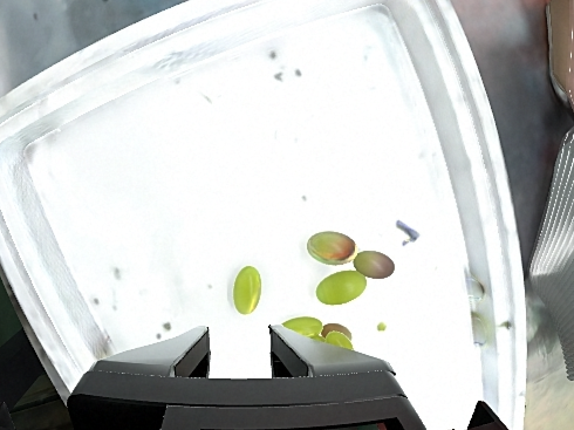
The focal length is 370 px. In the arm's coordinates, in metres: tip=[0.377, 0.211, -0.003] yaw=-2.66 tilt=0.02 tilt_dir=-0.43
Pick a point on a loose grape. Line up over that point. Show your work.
Loose grape: pixel (247, 278)
Spot straight below the gripper: (241, 281)
Gap right in the image ≈ 0.004 m
Gap up in the image ≈ 0.003 m
Image right, in the arm's axes = (cos(yaw), sin(yaw)) = (cos(-2.66), sin(-2.66)) = (-0.886, -0.463)
Image up, in the arm's axes = (-sin(yaw), cos(yaw)) = (0.463, -0.886)
Move = gap right × image right + gap up × image up = 0.004 × (-0.886, -0.463) + 0.003 × (0.463, -0.886) = (-0.002, -0.005) m
Target = tip + move = (0.377, 0.211) + (-0.002, -0.005) = (0.375, 0.206) m
Distance to move = √((-0.002)² + (-0.005)²) = 0.005 m
Already lined up (within 0.02 m)? 0.005 < 0.02, so yes
